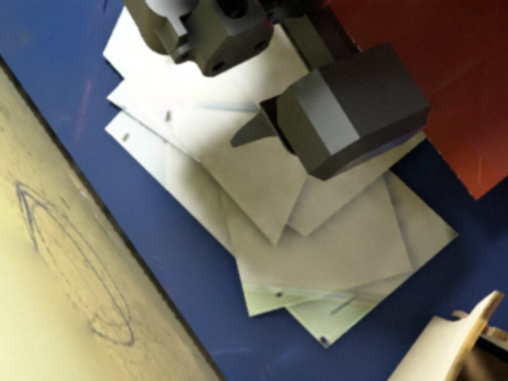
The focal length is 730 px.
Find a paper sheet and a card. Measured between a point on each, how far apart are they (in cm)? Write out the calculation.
Paper sheet: pixel (341, 308), depth ≈ 44.6 cm
Card: pixel (294, 269), depth ≈ 45.1 cm
Gap across the image ≈ 3.7 cm
Depth gap = 45.1 - 44.6 = 0.5 cm
Straight-line distance = √(gap across the image² + depth gap²) = √(3.7² + 0.5²) = 3.7 cm
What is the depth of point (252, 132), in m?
0.360
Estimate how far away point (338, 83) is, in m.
0.293
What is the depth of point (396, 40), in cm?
39.5
